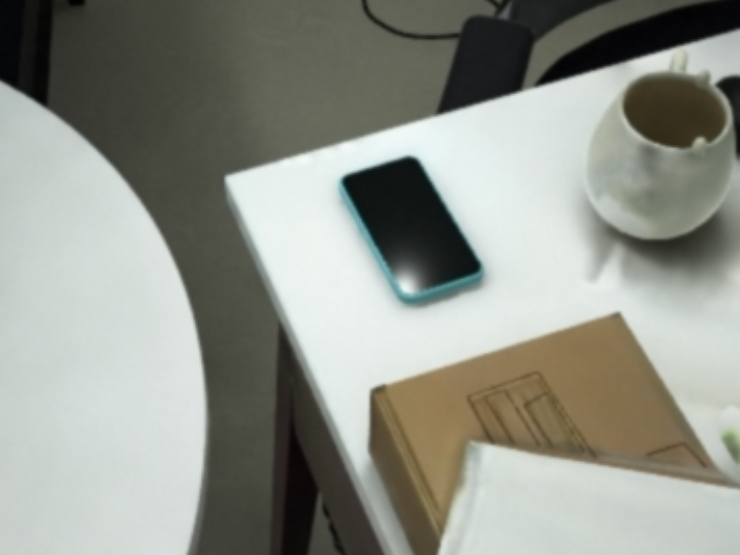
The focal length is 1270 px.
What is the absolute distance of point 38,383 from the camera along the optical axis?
2.969 ft

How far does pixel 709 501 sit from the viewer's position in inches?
29.84

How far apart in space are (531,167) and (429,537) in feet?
1.277

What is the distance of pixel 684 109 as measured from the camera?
101.4cm

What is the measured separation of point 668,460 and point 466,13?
5.423 ft

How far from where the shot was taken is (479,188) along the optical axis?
1036mm

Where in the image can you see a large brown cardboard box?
[576,389]

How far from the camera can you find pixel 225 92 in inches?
85.95

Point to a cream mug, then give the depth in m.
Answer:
[668, 142], 1.039 m

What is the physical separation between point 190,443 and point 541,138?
40.7 centimetres

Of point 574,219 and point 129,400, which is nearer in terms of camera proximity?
point 129,400

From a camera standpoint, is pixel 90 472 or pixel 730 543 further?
pixel 90 472

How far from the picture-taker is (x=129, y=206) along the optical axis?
3.325 feet

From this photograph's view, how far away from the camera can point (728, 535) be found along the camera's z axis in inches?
28.97

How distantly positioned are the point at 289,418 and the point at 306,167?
0.217m

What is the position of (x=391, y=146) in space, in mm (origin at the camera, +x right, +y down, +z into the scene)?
(18, -109, 1065)

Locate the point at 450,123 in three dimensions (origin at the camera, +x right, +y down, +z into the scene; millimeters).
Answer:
(68, -130, 1083)

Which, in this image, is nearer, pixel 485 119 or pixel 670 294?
pixel 670 294

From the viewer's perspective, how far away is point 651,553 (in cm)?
72.2
